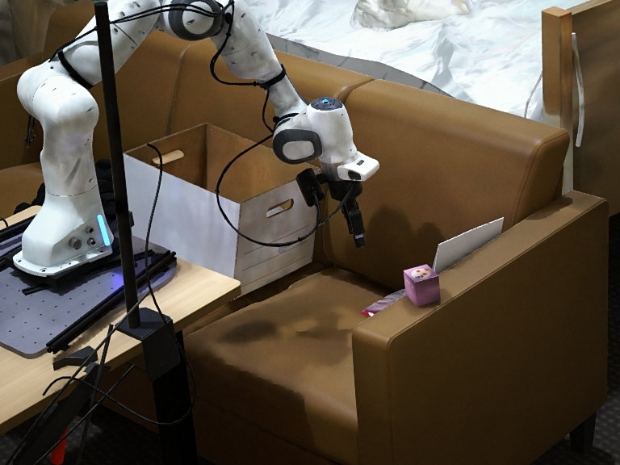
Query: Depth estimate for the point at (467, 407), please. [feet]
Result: 11.2
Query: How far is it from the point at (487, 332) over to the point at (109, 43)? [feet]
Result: 3.5
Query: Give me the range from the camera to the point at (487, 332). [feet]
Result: 11.2
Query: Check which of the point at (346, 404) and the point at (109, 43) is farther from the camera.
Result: point at (346, 404)
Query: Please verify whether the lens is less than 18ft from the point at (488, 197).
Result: yes
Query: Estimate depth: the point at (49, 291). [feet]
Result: 10.9
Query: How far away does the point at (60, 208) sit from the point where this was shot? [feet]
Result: 10.9
